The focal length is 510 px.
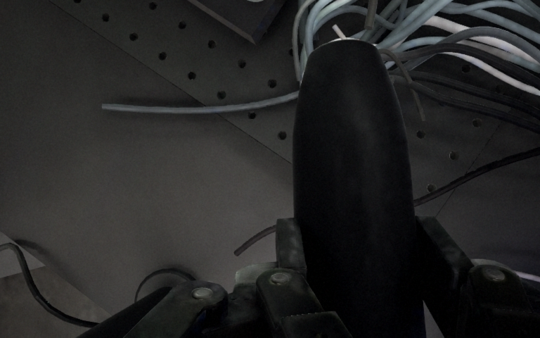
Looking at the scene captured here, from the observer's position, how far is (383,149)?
15.3cm

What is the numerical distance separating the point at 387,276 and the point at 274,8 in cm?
21.8

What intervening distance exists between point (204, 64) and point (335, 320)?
27.8 cm

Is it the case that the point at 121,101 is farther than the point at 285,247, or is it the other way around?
the point at 121,101

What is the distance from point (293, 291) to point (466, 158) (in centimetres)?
24.7

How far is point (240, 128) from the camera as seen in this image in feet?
1.140

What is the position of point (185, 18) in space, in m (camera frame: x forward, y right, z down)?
(0.353, -0.058, -0.104)

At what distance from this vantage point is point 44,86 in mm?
383

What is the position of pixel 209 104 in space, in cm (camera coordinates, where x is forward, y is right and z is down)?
(35.0, -4.2, -4.4)

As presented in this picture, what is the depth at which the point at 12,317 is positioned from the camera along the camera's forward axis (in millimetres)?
1296

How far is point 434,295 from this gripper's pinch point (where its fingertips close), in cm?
3.3

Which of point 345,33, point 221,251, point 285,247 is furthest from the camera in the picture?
point 221,251

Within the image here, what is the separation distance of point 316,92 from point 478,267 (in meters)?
0.072

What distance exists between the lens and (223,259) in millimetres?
365

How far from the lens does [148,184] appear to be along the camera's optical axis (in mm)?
373

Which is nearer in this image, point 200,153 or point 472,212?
point 472,212

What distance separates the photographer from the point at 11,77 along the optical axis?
1.268 ft

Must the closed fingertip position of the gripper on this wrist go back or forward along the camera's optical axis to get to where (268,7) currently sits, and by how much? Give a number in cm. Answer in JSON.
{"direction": "forward", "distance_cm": 13.6}

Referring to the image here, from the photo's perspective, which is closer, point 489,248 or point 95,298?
point 489,248

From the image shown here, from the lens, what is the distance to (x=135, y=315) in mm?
291

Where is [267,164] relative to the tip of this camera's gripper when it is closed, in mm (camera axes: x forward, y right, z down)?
(191, -29, -28)

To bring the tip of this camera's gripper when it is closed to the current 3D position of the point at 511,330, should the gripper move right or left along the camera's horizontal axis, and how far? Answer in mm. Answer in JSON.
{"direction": "right", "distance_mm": 18}

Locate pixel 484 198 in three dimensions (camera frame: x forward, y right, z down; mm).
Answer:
(343, 145, 20)

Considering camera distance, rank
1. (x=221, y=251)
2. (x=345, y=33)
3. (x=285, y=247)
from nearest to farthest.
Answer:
(x=285, y=247)
(x=345, y=33)
(x=221, y=251)

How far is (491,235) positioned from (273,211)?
14.9 centimetres

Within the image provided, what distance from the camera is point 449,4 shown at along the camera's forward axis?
32.2cm

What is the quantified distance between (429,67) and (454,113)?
33mm
